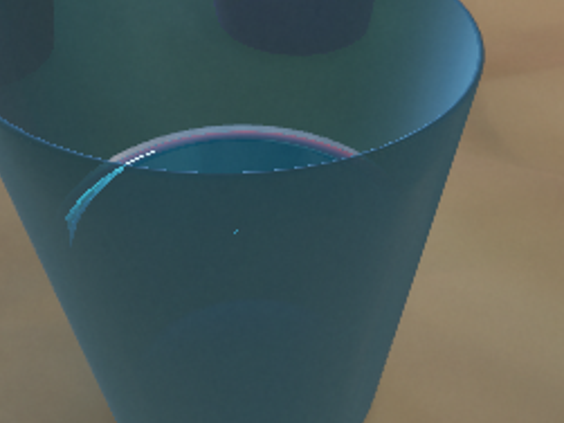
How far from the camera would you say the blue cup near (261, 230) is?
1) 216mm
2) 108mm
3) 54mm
2
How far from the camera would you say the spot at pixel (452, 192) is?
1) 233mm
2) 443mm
1
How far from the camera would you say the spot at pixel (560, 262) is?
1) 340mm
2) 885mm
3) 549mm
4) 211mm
4
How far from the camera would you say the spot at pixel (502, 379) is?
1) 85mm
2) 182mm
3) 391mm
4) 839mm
2
